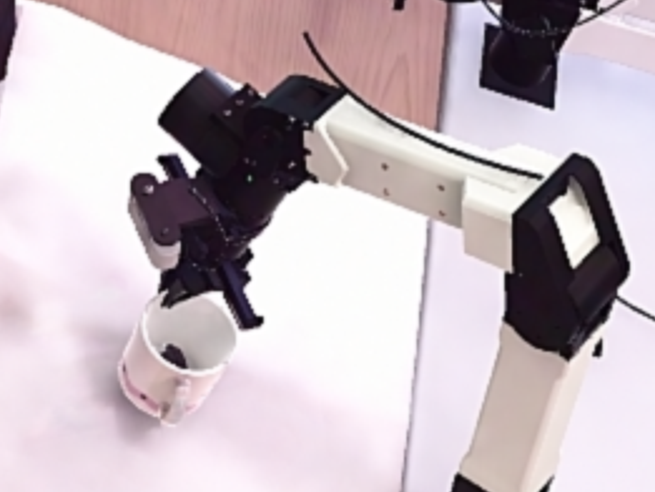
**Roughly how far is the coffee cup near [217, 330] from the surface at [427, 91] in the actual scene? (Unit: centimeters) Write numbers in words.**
forty-five centimetres

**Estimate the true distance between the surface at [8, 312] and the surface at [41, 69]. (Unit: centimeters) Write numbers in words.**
twenty-six centimetres

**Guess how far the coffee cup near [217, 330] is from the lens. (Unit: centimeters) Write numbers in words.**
two hundred nine centimetres

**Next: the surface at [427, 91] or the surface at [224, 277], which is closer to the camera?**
the surface at [224, 277]

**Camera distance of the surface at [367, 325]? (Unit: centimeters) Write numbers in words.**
two hundred twenty-four centimetres

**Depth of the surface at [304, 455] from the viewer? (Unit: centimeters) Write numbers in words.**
two hundred fourteen centimetres

